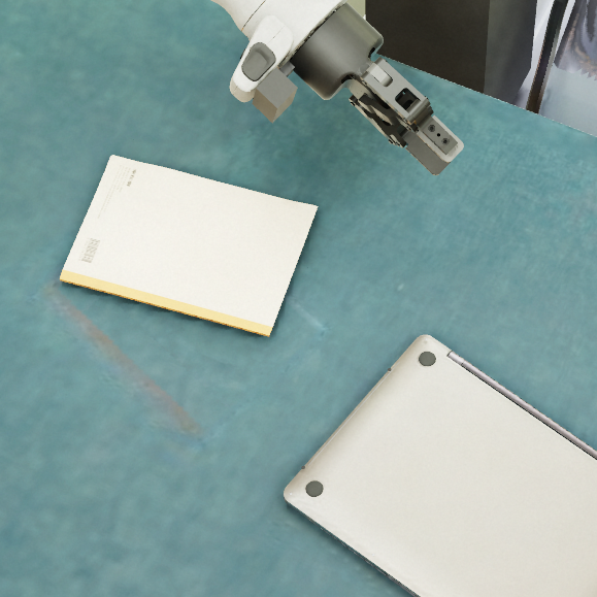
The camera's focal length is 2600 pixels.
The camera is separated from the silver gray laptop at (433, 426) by eight feet.
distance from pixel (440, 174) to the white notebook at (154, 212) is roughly one foot
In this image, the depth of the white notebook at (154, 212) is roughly eight feet.
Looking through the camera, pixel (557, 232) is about eight feet away.
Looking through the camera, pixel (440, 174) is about eight feet away.
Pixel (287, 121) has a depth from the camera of eight feet.
